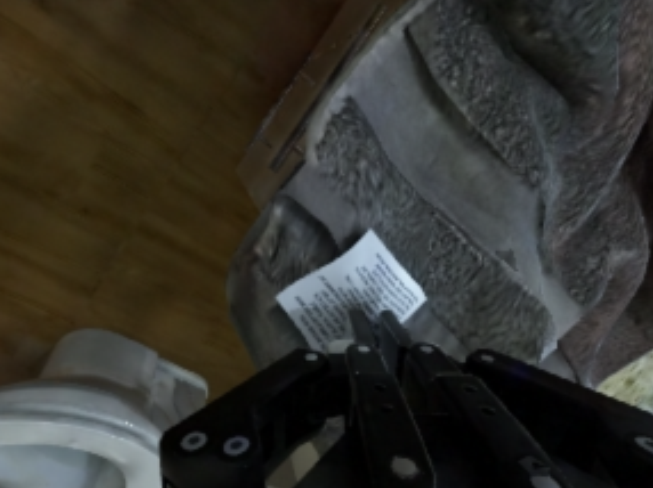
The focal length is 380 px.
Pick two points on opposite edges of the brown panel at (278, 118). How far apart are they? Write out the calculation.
Actual span ≈ 29.6 cm
Edges: (239, 176), (324, 52)
Span in pixels = √((324 − 239)² + (176 − 52)²) = 150 px
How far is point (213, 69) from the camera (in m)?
0.90
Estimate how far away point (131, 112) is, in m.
0.90
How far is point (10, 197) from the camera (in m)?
0.90
